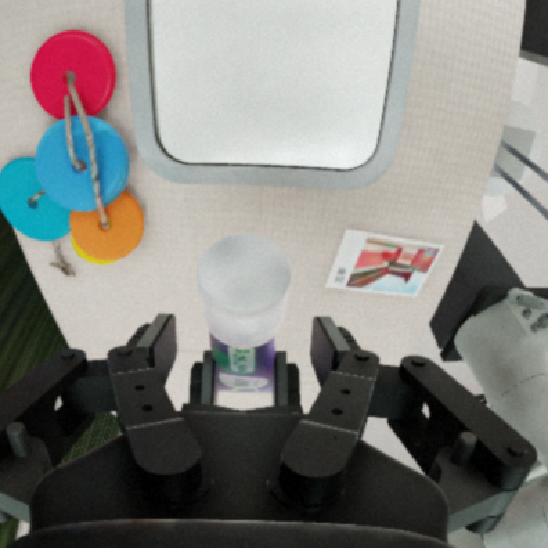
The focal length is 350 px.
State whether the white bin at (310, 76) appears left or right of the gripper.
Answer: right
What's the horizontal offset of the blue disc at (50, 150) from the tool tip in this view (cm)? Digits only. Positive means right.
Answer: -19.8
gap between jaw tips and the red disc at (80, 46) (cm)? Digits only.
Answer: 29.8
How should I move, left or right, to get my gripper in line with point (330, 74)?
Answer: right
